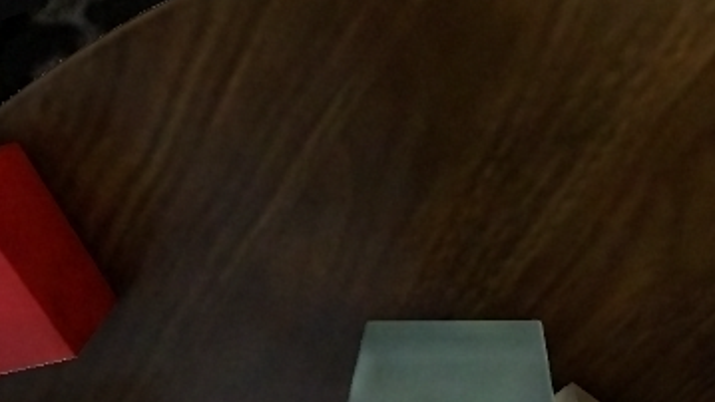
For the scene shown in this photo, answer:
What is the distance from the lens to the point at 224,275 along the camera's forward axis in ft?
0.711

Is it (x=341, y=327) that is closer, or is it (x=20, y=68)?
(x=341, y=327)

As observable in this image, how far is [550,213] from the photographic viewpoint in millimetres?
191

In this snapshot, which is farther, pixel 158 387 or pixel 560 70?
pixel 158 387

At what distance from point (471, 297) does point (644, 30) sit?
0.100m

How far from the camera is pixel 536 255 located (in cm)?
19.9

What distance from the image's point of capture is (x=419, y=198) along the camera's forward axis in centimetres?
19.4

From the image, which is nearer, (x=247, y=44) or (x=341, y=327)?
(x=247, y=44)

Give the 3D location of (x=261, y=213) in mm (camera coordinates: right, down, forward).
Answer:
(-28, 4, 204)

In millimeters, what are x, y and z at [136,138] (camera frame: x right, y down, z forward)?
(-63, -18, 196)

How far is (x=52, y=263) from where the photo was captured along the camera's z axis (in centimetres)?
20.2

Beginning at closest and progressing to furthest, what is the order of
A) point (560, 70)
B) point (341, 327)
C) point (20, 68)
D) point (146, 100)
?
point (560, 70)
point (146, 100)
point (341, 327)
point (20, 68)

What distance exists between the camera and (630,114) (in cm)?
17.3

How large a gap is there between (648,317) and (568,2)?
0.367 feet

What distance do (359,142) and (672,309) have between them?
0.120m

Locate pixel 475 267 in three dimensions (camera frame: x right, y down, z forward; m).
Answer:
(0.039, 0.022, 0.204)

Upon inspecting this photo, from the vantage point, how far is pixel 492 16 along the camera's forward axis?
6.51 inches

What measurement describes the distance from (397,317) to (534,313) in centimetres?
4.7

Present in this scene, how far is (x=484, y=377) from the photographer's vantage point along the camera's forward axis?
0.148 metres

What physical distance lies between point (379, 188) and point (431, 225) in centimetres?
2.1

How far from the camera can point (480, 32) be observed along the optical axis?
0.550 feet

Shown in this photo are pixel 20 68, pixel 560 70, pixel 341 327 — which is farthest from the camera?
pixel 20 68
